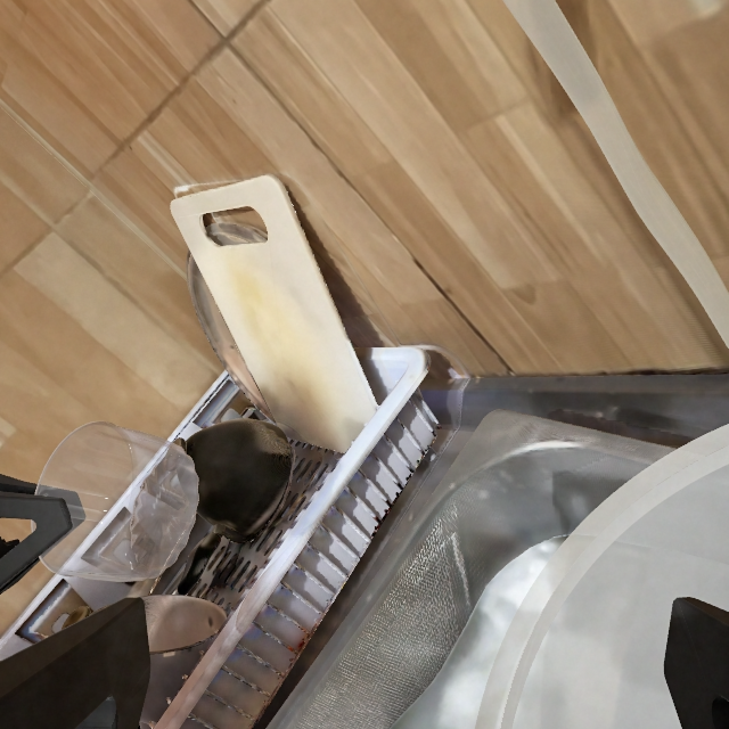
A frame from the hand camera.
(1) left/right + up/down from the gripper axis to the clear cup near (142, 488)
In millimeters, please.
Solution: 112 mm to the left; 85 mm down.
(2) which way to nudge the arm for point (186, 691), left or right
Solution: Left.
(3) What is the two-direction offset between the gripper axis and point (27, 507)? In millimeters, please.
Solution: 161 mm to the left; 88 mm down.
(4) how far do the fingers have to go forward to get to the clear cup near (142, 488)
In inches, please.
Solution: 8.5 in.
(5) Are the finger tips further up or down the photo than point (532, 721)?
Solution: Up.
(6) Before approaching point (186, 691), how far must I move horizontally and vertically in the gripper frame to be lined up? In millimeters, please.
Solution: 126 mm to the left; 280 mm down.
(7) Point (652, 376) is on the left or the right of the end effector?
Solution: Right.
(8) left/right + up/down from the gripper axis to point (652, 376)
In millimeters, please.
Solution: 194 mm to the right; 83 mm down.
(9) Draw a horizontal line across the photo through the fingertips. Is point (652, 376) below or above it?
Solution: Above.
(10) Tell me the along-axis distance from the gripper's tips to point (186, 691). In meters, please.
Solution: 0.300 m.
